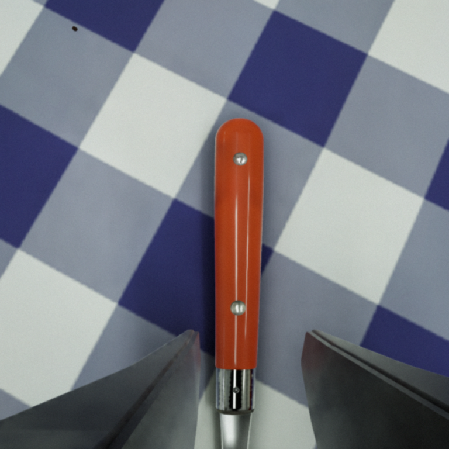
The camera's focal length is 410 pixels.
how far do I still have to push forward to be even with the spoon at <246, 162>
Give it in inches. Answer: Roughly 2.6 in ahead of the tips.
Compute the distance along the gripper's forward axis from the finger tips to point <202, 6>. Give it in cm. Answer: 12.5 cm forward.
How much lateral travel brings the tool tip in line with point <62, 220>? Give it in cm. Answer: 6.6 cm to the left, approximately.
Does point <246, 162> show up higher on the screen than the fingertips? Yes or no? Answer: Yes.
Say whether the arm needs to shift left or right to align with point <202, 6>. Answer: Easy: left.
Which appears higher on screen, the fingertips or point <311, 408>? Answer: The fingertips are higher in the picture.
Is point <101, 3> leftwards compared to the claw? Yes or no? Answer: yes
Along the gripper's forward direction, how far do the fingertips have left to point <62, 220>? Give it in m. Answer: I'd say 0.064 m.
